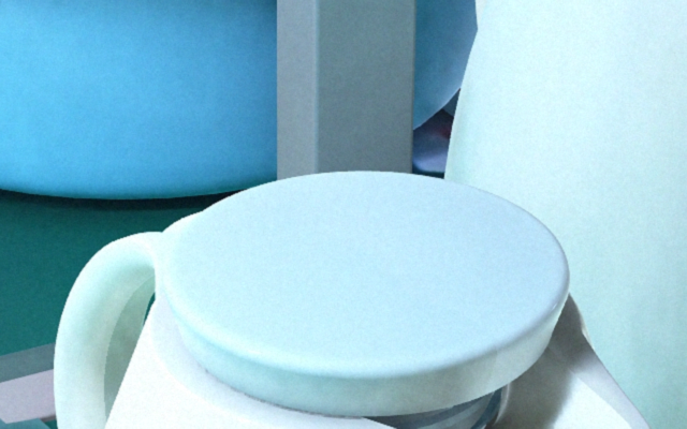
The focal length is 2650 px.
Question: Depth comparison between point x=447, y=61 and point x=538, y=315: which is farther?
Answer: point x=447, y=61

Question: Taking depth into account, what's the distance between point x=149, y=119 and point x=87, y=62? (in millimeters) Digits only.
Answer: 34

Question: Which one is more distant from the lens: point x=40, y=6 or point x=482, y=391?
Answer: point x=40, y=6

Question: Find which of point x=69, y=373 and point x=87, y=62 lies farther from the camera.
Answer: point x=87, y=62

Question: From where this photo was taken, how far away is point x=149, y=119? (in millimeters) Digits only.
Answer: 967

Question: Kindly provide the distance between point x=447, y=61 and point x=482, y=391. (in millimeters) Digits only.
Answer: 520

